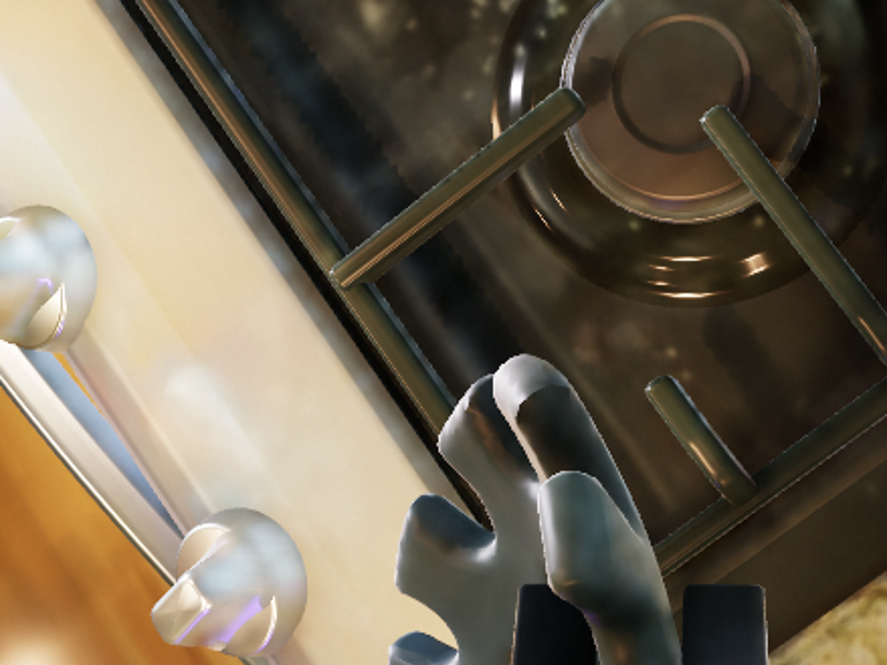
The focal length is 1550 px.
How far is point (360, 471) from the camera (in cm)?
48.1
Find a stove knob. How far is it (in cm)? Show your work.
Pixel: (225, 579)
Endpoints: (211, 648), (269, 517)
Apparent span = √((269 − 211)² + (648 − 517)²) = 143 px
True span ≈ 4.7 cm
Depth = focal length × true span ÷ apparent span = 1550 × 4.7 ÷ 143 = 50.9 cm
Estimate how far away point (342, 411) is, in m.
0.48
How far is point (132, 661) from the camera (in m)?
1.51
